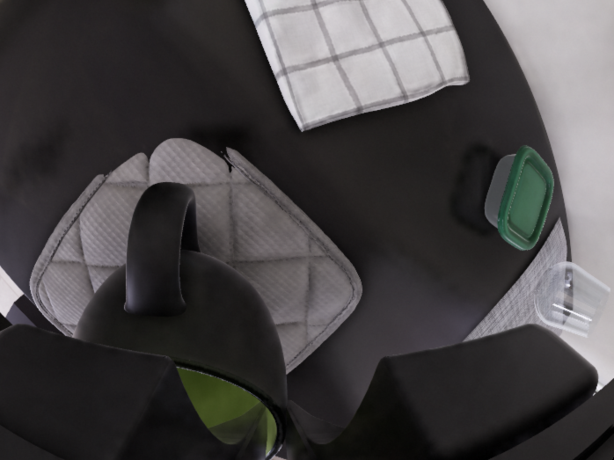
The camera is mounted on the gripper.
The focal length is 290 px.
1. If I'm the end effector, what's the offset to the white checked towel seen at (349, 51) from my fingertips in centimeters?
right by 4.9 cm, up by 17.1 cm and forward by 10.4 cm
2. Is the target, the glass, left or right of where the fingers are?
right
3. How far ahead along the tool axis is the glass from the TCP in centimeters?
about 7.6 cm
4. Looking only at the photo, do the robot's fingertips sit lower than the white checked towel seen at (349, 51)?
yes
